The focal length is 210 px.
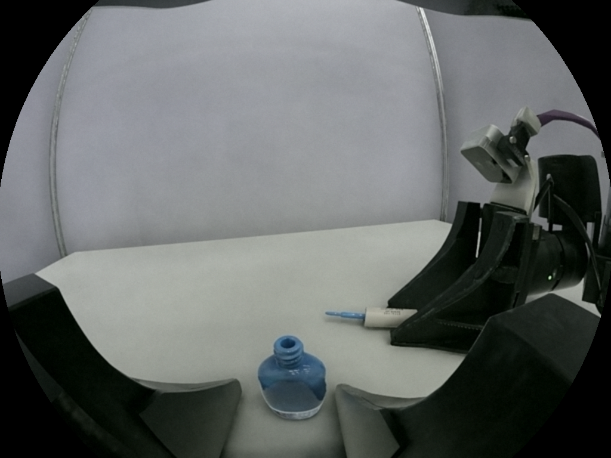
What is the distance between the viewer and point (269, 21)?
0.361m

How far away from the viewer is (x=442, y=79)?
478 mm

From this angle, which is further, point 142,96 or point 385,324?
point 142,96

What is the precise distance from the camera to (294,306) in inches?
7.83

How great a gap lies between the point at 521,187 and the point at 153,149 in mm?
599

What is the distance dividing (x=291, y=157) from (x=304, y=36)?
349mm

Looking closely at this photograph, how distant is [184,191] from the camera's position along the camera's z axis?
0.418 meters

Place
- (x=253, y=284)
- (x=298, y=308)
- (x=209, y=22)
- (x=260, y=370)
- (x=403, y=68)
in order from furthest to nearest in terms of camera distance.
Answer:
(x=403, y=68) → (x=209, y=22) → (x=253, y=284) → (x=298, y=308) → (x=260, y=370)

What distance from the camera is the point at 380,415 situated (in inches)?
1.41

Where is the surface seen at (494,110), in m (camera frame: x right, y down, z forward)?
(0.496, -0.310, 0.335)

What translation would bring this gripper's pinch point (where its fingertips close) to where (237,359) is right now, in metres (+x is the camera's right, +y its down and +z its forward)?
(-0.039, 0.013, 0.032)

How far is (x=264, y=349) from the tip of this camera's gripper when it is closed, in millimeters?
49

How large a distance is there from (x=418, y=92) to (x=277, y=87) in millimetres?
429

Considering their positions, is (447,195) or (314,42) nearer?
(314,42)

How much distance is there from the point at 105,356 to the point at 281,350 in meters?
0.168

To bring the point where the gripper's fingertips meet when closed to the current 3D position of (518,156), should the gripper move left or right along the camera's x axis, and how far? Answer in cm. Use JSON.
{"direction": "right", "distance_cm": 14.6}

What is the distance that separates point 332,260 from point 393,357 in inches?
7.86

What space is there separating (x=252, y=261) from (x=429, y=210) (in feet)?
1.793

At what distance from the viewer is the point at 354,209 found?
20.53 inches

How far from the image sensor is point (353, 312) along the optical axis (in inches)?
7.21

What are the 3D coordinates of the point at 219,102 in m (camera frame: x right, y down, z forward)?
(-0.193, -0.285, 0.394)

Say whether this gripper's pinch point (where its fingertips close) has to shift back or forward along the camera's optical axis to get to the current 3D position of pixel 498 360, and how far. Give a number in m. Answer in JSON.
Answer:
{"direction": "back", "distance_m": 0.083}

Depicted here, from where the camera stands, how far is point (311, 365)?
7.8cm

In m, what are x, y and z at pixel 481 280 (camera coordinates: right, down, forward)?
(0.105, 0.031, 0.093)

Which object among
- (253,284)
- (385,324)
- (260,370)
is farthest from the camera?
(253,284)

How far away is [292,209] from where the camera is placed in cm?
48.6

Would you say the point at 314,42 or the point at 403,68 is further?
the point at 403,68
